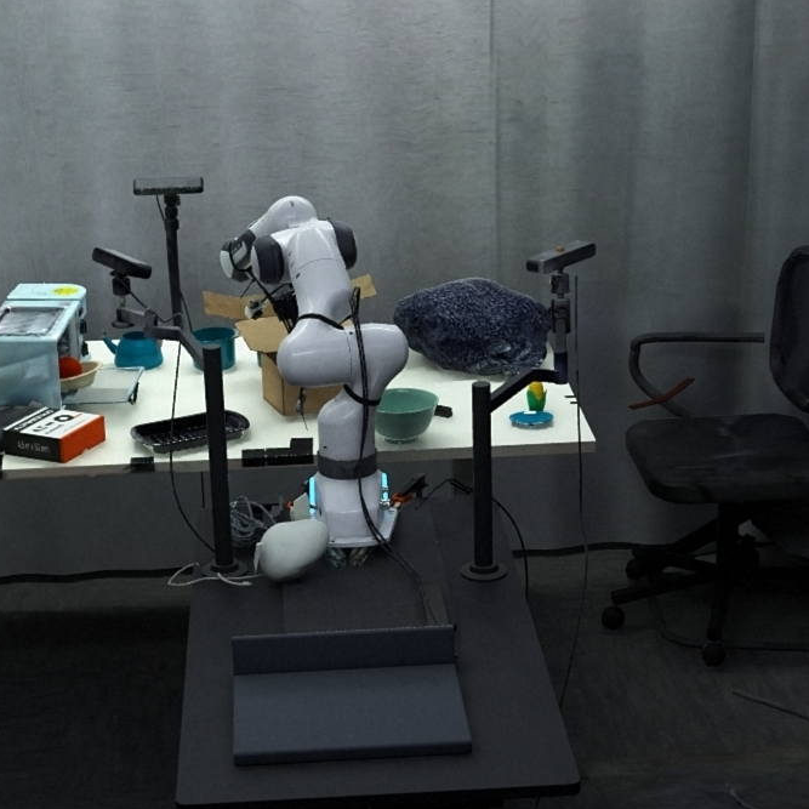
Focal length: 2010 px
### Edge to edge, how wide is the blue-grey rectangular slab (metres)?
0.37 m

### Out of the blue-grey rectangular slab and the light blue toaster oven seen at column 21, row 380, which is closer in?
the blue-grey rectangular slab

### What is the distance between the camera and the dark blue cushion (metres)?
4.76 m

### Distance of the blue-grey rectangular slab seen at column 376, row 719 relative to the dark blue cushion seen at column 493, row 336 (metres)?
1.73 m

